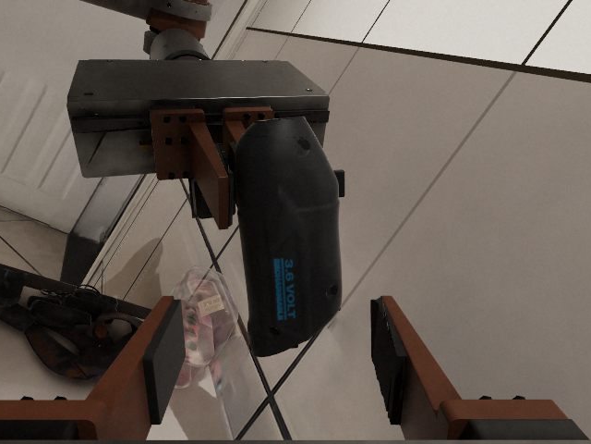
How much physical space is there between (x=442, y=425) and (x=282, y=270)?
9.3 centimetres

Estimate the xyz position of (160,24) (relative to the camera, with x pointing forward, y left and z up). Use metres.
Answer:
(0.370, 0.123, 0.179)

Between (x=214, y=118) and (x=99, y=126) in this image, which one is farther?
(x=214, y=118)

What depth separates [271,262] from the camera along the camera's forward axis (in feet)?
0.571

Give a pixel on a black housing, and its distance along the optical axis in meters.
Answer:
[307,191], 0.169 meters

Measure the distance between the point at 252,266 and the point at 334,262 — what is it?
0.037 metres

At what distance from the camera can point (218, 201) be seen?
175 mm

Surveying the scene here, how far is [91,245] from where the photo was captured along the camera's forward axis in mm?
1813

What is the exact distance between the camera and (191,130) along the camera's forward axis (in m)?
0.207

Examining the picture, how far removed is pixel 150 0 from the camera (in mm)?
363

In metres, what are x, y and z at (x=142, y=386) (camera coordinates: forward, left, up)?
(0.120, 0.045, -0.048)

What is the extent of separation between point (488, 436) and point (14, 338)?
35.5 cm

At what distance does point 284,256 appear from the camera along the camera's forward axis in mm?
173

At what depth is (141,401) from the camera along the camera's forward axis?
119mm

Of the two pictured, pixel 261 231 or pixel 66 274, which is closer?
pixel 261 231

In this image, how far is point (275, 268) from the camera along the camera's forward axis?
0.574ft

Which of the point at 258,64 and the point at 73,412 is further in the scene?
the point at 258,64

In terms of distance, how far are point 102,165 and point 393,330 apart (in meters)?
0.178
